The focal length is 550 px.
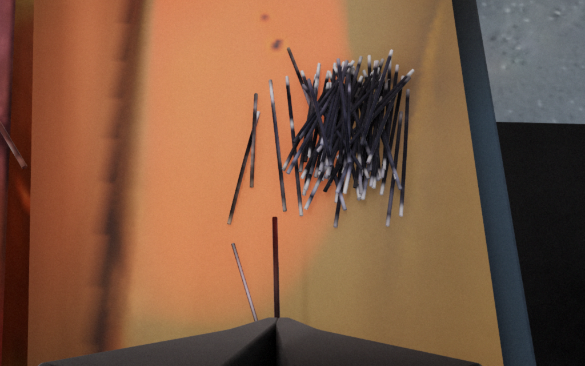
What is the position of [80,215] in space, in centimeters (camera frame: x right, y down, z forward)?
(-7.1, 1.1, 18.3)

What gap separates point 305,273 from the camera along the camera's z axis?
17.4 centimetres

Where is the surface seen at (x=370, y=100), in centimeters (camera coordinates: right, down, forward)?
(2.8, -2.9, 19.4)

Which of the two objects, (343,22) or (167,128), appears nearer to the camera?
(167,128)

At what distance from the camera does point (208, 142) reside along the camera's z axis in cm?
19.6

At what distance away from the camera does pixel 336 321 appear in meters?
0.167

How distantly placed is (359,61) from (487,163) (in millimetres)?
61

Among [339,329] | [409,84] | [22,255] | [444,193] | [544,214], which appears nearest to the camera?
[22,255]

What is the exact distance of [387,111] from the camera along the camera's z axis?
7.57 inches

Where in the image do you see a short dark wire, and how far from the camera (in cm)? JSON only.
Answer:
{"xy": [275, 237], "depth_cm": 13.8}

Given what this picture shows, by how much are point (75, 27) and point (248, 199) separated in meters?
0.106

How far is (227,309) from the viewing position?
16.9 centimetres

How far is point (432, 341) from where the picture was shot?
0.165 metres

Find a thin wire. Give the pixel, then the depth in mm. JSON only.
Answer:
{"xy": [234, 248], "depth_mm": 176}

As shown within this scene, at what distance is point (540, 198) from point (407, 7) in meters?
0.634

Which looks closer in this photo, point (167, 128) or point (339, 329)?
point (339, 329)

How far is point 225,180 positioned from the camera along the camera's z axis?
0.189 metres

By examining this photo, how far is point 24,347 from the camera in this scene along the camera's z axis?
136 mm
